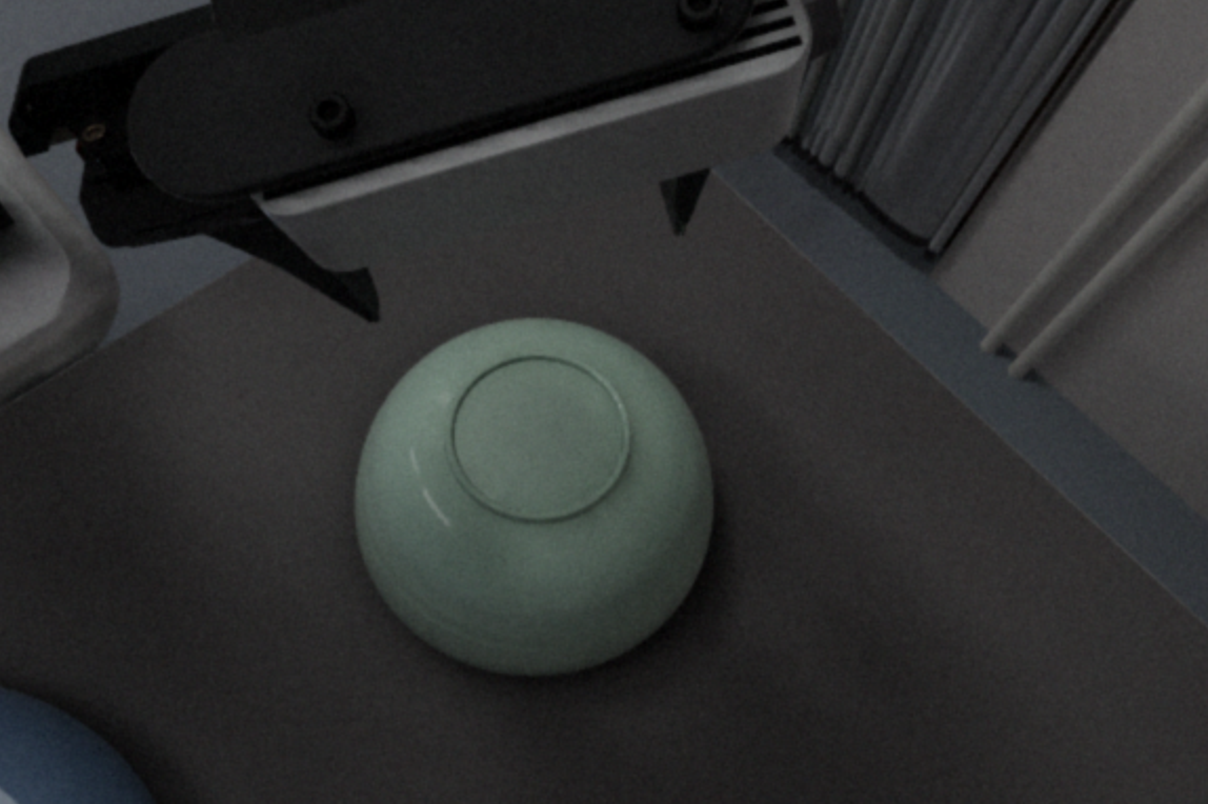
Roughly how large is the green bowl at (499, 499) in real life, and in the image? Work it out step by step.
True size ≈ 12.3 cm
Edges: (534, 317), (534, 675)
Size in pixels = 675 − 317 = 358 px
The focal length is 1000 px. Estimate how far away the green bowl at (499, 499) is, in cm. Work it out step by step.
Depth = focal length × true size ÷ size in pixels = 1000 × 12.3 ÷ 358 = 34.4 cm
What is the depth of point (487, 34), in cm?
12.6
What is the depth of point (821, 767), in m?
0.34
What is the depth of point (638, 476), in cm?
33.0
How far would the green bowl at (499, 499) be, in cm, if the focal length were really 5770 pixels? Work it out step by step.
Depth = focal length × true size ÷ size in pixels = 5770 × 12.3 ÷ 358 = 198.2 cm
